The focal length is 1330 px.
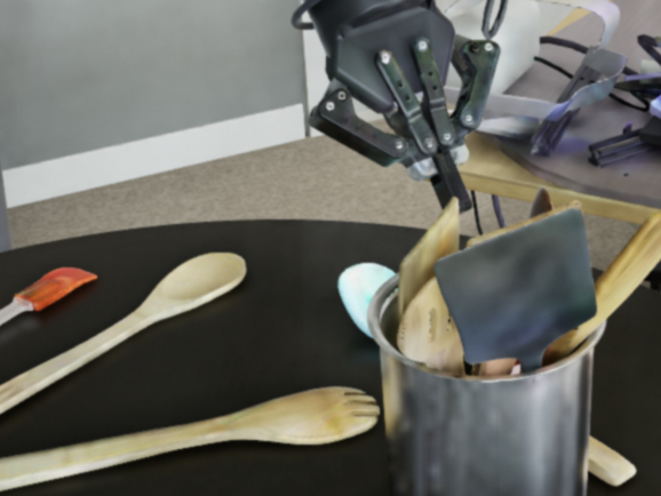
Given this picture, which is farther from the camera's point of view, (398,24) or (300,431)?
(300,431)

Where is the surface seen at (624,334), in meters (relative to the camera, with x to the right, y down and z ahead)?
(0.236, 0.069, 1.065)

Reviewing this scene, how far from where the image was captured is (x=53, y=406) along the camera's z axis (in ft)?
3.372

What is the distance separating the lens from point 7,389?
1032 millimetres

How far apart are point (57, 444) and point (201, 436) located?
0.360ft

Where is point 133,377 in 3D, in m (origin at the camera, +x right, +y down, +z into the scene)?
(-0.155, 0.102, 1.054)

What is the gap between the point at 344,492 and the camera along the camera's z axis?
0.920 metres

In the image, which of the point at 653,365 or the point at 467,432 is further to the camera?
the point at 653,365

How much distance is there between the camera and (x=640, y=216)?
1.302m

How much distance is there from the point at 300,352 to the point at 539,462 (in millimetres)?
314

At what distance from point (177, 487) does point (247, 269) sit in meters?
0.295

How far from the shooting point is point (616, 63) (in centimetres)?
147.0

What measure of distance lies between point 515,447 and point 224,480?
0.243 m

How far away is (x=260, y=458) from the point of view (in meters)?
0.957

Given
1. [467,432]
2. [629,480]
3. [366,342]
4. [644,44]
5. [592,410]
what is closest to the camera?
[467,432]

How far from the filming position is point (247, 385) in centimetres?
103.5

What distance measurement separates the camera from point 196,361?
106.8 cm

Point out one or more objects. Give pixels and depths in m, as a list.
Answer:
- red-headed scraper [66,284]: 1.169 m
- silver utensil holder [519,434]: 0.781 m
- wooden salad fork [301,424]: 0.973 m
- wooden spoon [194,289]: 1.154 m
- turner [500,300]: 0.687 m
